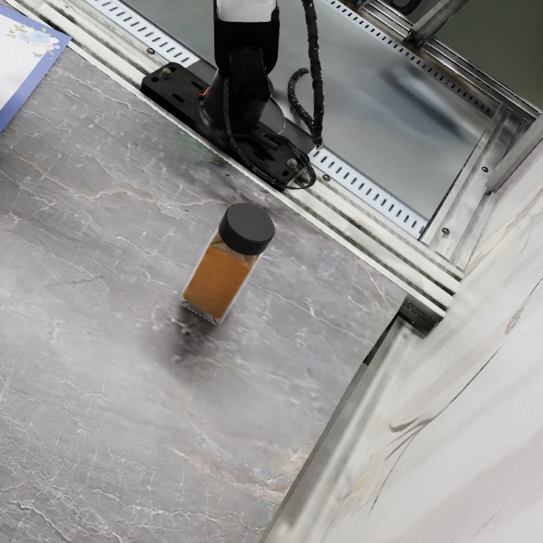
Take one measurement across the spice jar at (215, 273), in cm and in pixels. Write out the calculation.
Physical span ≈ 4.3 cm
Endpoints: (197, 263), (241, 289)
Apparent span = √((241 − 197)² + (289 − 263)²) = 51 px
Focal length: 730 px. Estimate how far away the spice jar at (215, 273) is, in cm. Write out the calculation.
Depth = focal length × physical span / apparent span = 730 × 4.3 / 51 = 61.5 cm
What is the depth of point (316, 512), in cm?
60.2
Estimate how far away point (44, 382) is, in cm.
54.2
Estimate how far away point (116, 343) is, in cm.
59.0
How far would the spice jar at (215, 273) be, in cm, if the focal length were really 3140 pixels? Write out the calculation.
Depth = focal length × physical span / apparent span = 3140 × 4.3 / 51 = 264.7 cm
